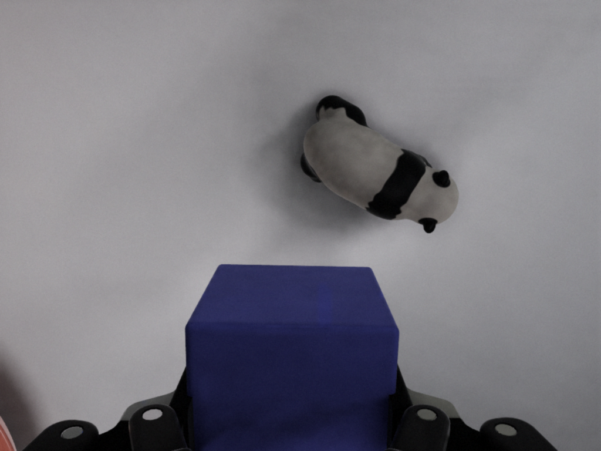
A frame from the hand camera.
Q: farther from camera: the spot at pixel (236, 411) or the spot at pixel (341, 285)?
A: spot at pixel (341, 285)
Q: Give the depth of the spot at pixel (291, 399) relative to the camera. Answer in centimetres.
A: 14.7
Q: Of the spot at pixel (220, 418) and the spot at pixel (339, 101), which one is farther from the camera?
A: spot at pixel (339, 101)
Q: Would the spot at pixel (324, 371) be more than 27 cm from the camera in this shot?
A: no
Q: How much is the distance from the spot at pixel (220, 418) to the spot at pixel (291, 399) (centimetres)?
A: 2.1
